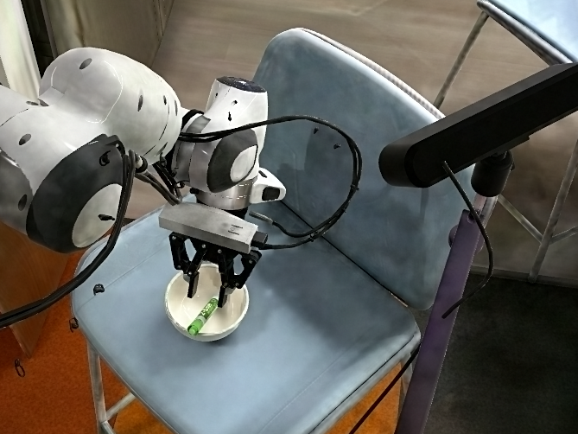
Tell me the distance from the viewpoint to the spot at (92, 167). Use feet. about 2.8 feet
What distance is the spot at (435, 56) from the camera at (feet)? about 9.1 feet
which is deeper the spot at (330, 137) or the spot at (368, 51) the spot at (368, 51)
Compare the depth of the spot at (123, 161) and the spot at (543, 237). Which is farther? the spot at (543, 237)
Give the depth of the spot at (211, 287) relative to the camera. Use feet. about 5.1 feet
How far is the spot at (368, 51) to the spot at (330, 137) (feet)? about 4.3 feet
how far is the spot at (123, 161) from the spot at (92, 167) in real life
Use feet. about 0.1 feet
